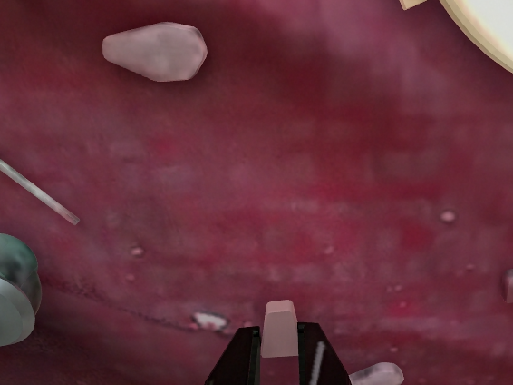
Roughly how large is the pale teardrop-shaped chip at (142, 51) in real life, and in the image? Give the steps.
True span ≈ 1.9 cm
Endpoints: (102, 51), (207, 51)
Span in the image = 207 − 102 = 105 px
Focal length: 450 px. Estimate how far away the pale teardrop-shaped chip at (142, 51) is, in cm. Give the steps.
Depth = focal length × true span / span in the image = 450 × 1.9 / 105 = 8.1 cm
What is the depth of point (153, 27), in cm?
8.1
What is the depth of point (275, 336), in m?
0.10
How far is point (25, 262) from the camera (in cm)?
10.2
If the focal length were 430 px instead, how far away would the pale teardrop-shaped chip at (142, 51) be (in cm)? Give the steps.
Depth = focal length × true span / span in the image = 430 × 1.9 / 105 = 7.8 cm
